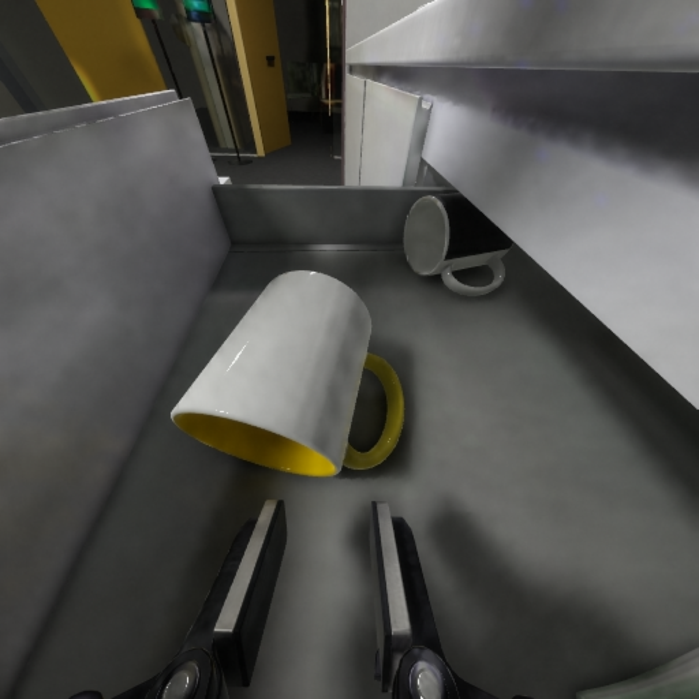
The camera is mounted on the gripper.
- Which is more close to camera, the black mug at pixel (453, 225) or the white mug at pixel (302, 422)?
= white mug
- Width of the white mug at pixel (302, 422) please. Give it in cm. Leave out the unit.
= 10.8
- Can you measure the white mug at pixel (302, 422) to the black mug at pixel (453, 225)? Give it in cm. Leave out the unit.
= 23.0
